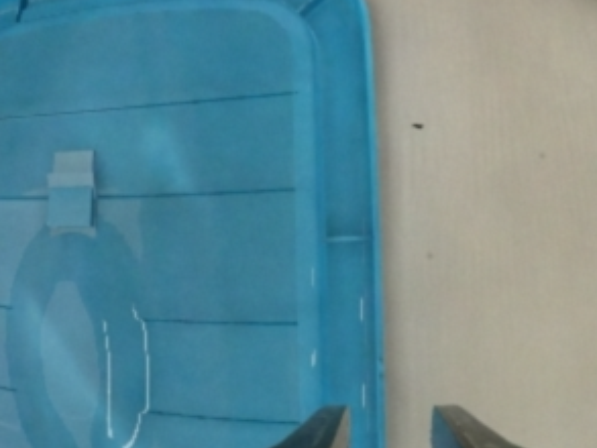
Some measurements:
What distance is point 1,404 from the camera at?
19.8cm
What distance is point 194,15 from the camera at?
19.3cm
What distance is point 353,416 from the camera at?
18.2cm
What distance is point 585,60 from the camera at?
18.1cm
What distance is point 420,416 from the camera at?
18.1cm
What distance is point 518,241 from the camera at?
18.0cm
